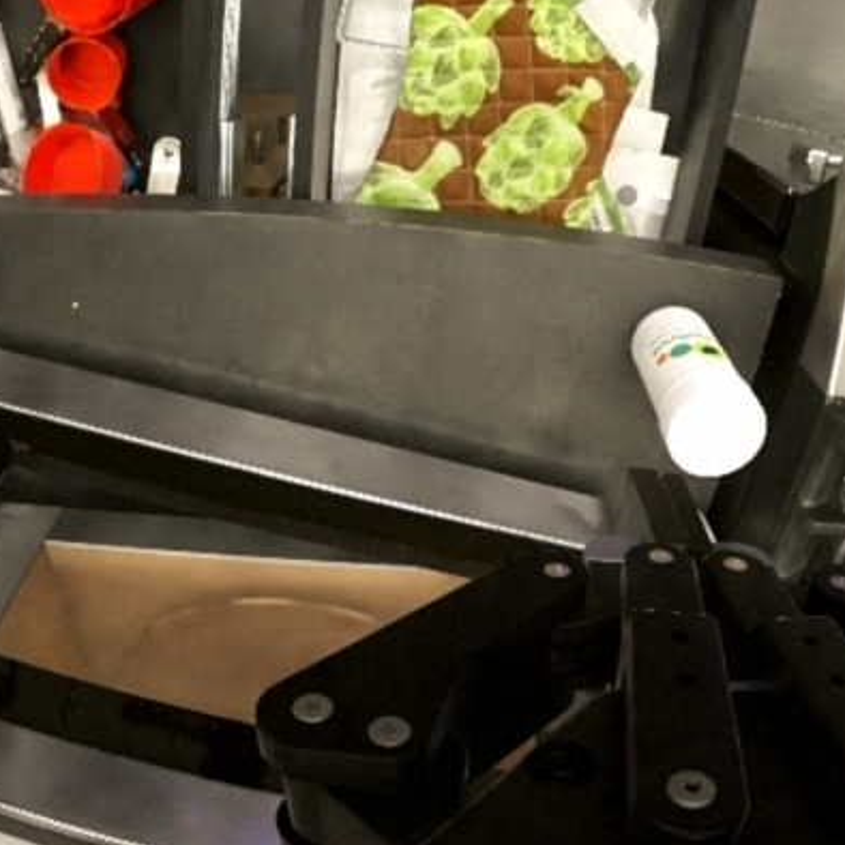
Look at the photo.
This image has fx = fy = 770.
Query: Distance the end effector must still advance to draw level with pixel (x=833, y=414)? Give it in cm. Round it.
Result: 24 cm.
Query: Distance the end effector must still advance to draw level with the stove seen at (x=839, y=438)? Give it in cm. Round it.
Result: 23 cm.
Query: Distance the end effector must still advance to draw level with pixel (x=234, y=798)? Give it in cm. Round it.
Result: 3 cm.
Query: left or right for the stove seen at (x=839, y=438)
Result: Right.
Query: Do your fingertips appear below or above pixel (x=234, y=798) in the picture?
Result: Above.
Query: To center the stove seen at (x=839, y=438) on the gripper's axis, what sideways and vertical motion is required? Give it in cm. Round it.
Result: 15 cm to the right, 7 cm down.
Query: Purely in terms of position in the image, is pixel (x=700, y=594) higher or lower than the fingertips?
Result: Lower.
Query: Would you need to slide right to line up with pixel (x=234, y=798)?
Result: No.
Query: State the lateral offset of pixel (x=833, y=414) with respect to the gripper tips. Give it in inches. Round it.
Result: 6 in to the right.
